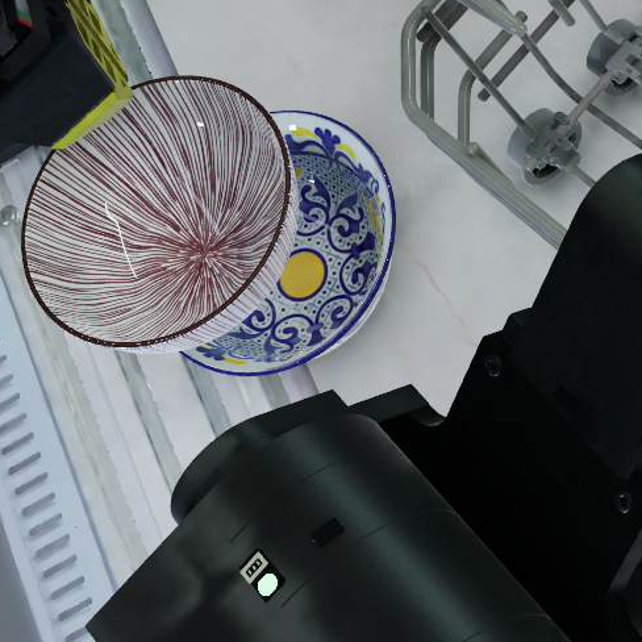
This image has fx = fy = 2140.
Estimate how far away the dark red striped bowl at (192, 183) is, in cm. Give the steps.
Actual size ≈ 11.5 cm
Edges: (47, 315), (279, 129)
Size in the image = √((279 - 47)² + (315 - 129)²) = 297 px
Distance from the camera = focal length · actual size / size in the image = 2140 · 11.5 / 297 = 82.9 cm
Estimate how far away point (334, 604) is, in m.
0.394
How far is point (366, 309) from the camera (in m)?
0.905
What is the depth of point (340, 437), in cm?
41.9
